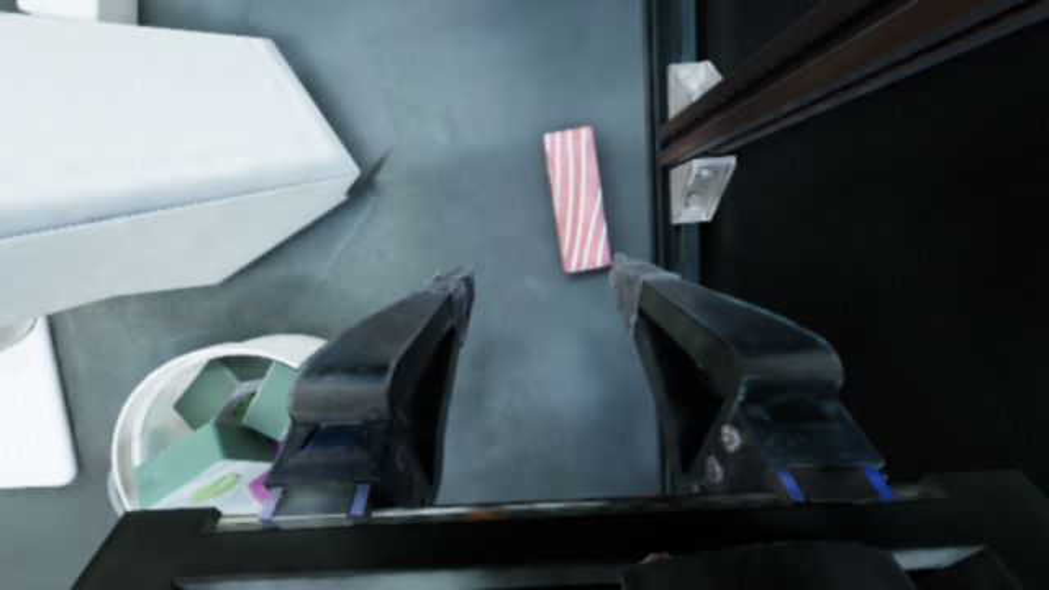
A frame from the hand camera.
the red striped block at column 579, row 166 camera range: 21.0cm
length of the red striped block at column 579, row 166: 7.6cm
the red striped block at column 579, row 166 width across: 2.7cm
